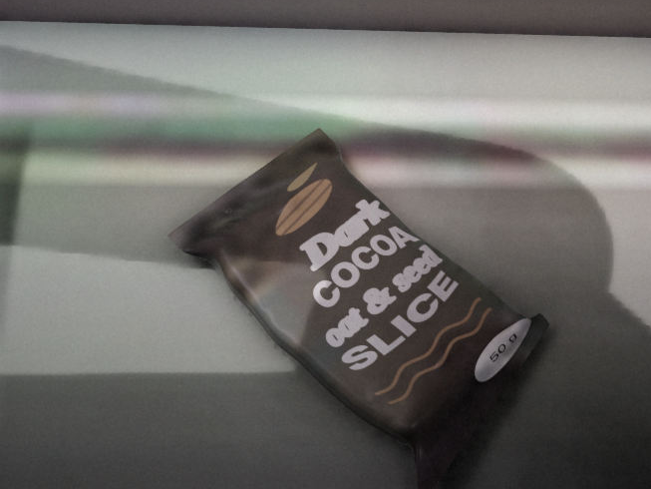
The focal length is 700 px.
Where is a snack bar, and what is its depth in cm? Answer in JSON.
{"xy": [450, 333], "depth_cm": 22.8}
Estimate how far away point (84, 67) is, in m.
0.293
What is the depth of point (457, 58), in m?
0.311
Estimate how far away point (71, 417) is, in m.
0.221
